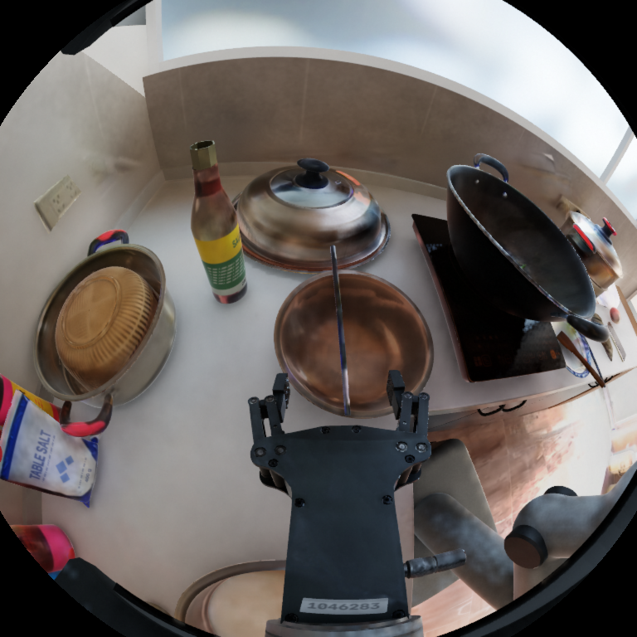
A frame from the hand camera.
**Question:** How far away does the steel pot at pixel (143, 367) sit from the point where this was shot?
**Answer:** 26.5 cm

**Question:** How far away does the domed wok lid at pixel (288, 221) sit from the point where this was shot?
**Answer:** 40.7 cm

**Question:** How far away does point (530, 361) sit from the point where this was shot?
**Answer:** 32.4 cm

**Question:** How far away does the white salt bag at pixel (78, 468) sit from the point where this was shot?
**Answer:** 18.3 cm

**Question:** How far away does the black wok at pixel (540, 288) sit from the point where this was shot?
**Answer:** 21.9 cm

